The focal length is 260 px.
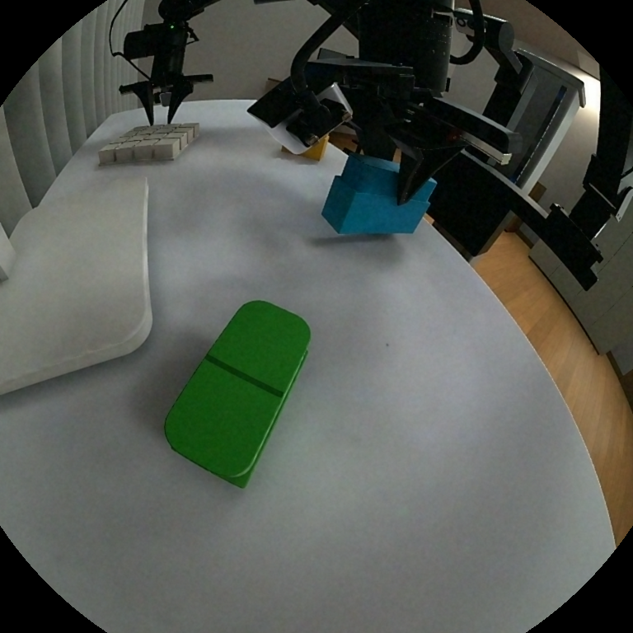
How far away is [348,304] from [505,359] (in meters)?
0.16

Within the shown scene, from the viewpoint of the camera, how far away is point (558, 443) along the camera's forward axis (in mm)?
147

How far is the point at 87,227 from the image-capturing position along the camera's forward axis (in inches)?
5.67

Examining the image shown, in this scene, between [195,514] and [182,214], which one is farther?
[182,214]

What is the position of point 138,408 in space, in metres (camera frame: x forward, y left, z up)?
(0.107, 0.091, -0.047)

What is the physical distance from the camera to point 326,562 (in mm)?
84

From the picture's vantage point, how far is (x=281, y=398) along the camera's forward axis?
7.4 cm

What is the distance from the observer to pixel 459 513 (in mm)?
107

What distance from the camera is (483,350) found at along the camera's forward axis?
0.19 m

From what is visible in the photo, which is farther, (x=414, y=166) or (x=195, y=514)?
(x=414, y=166)

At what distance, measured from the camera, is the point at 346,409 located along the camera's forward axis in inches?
5.37

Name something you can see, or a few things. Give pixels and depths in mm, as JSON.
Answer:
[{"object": "blue block", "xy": [361, 201], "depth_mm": 175}, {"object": "green block", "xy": [260, 343], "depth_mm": 83}]

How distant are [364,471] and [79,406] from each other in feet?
0.52

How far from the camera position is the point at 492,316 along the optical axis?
221mm

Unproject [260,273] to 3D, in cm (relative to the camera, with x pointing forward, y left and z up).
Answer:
(18.0, 3.9, 3.1)

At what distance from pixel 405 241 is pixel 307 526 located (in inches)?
10.12

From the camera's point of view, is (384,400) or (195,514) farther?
(384,400)

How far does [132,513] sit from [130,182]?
0.891ft
